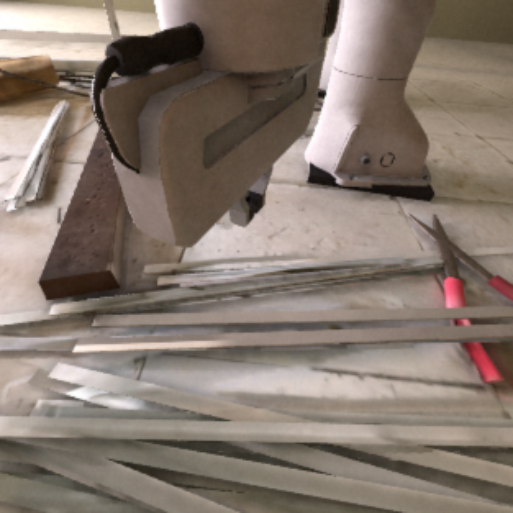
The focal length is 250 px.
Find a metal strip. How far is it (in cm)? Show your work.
Location: (97, 381)
Edge pixels: (52, 370), (281, 422)
Size in the image = √((281 − 52)² + (422 − 370)²) = 235 px
Physical size ≈ 18.2 cm
Distance = focal length × physical size ÷ size in the image = 250 × 18.2 ÷ 235 = 19.4 cm
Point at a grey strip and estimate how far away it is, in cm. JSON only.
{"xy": [382, 477], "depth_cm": 17.0}
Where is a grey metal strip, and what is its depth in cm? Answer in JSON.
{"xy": [302, 318], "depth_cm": 24.4}
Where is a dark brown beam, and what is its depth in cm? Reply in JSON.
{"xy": [99, 240], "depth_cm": 27.3}
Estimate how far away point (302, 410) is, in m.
0.198
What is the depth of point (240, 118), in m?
0.145
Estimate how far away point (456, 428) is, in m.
0.187
